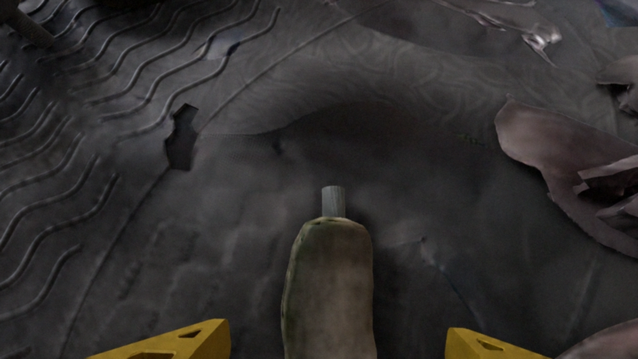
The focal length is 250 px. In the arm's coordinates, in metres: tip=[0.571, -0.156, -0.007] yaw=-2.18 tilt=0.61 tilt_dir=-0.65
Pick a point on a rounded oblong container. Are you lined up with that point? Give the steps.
Rounded oblong container: at (328, 262)
Going straight down, the gripper lands at: (334, 325)
Offset right in the image ≈ -0.002 m
Offset up in the image ≈ 0.023 m
Image right, in the arm's axes = (cos(yaw), sin(yaw)) = (cos(-2.18), sin(-2.18)) = (-0.572, -0.820)
Image up, in the arm's axes = (-sin(yaw), cos(yaw)) = (0.820, -0.572)
Move = offset right * image right + offset up * image up = -0.002 * (-0.572, -0.820) + 0.023 * (0.820, -0.572) = (0.020, -0.012) m
New position = tip + move = (0.571, -0.156) + (0.020, -0.012) = (0.591, -0.168) m
Distance to move = sqrt(0.020^2 + (-0.012)^2) = 0.023 m
Lined up (within 0.02 m)? 0.023 >= 0.02, so no
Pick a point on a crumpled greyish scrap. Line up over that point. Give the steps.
Crumpled greyish scrap: at (595, 182)
Going straight down, the gripper lands at: (334, 325)
Offset right in the image ≈ 0.111 m
Offset up in the image ≈ 0.058 m
Image right, in the arm's axes = (cos(yaw), sin(yaw)) = (cos(-2.18), sin(-2.18)) = (-0.572, -0.820)
Image up, in the arm's axes = (-sin(yaw), cos(yaw)) = (0.820, -0.572)
Move = offset right * image right + offset up * image up = 0.111 * (-0.572, -0.820) + 0.058 * (0.820, -0.572) = (-0.016, -0.124) m
New position = tip + move = (0.571, -0.156) + (-0.016, -0.124) = (0.555, -0.280) m
Distance to move = sqrt((-0.016)^2 + (-0.124)^2) = 0.125 m
Already lined up (within 0.02 m)? 0.125 >= 0.02, so no
